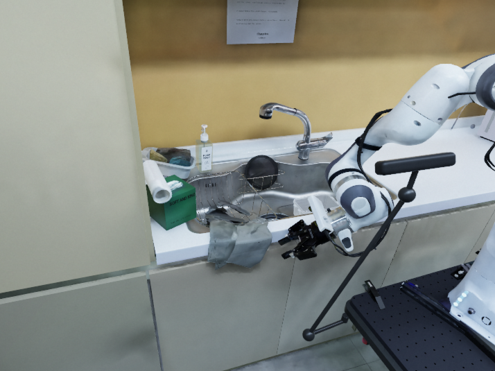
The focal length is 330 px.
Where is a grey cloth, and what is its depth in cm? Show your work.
Position in the image: (247, 253)
Edges: (243, 266), (260, 217)
Apparent size = sqrt((260 - 243)**2 + (266 - 217)**2) = 52 px
True size ~ 18.2 cm
Depth = focal length * true size / apparent size = 330 * 18.2 / 52 = 115.5 cm
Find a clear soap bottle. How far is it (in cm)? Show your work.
Position in the image: (204, 162)
Edges: (204, 140), (204, 172)
Apparent size = 172 - 140 = 32 px
True size ~ 14.2 cm
Depth = focal length * true size / apparent size = 330 * 14.2 / 32 = 146.4 cm
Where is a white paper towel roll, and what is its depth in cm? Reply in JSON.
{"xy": [152, 169], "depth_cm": 108.4}
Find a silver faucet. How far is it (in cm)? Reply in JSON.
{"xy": [304, 143], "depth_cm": 154.0}
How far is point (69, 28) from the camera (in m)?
0.654
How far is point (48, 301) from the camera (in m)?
0.995
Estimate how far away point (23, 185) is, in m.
0.788
